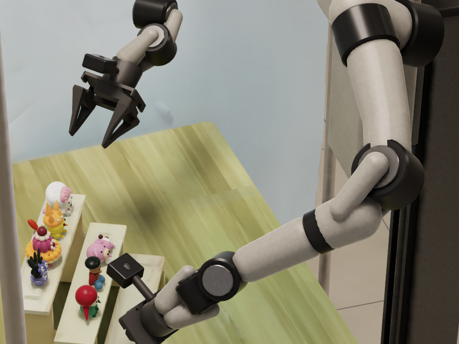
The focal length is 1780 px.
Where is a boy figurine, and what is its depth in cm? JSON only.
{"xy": [95, 261], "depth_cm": 279.0}
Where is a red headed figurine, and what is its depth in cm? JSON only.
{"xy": [87, 298], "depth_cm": 273.5}
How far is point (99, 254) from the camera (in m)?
2.847
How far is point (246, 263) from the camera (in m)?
2.535
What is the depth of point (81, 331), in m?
2.738
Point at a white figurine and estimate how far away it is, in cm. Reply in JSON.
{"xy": [52, 192], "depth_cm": 285.1}
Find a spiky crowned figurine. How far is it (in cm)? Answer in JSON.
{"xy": [55, 225], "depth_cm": 280.6}
